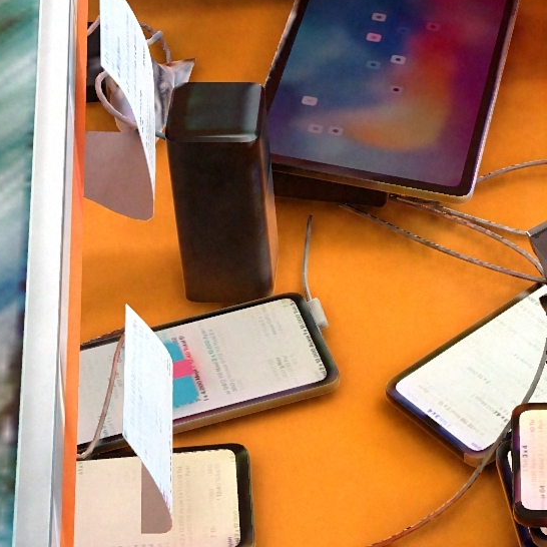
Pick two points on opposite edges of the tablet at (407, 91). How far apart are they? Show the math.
Real size ≈ 14.3 cm
Endpoints: (270, 68), (493, 107)
Apparent size = √((493 - 270)² + (107 - 68)²) = 226 px
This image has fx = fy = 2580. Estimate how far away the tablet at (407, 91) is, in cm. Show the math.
Depth = focal length · real size / apparent size = 2580 · 14.3 / 226 = 163.2 cm
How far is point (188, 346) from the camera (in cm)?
151.2
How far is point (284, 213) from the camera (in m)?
1.606
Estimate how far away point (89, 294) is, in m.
1.567
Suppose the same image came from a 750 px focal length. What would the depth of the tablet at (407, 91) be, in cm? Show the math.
Depth = focal length · real size / apparent size = 750 · 14.3 / 226 = 47.5 cm
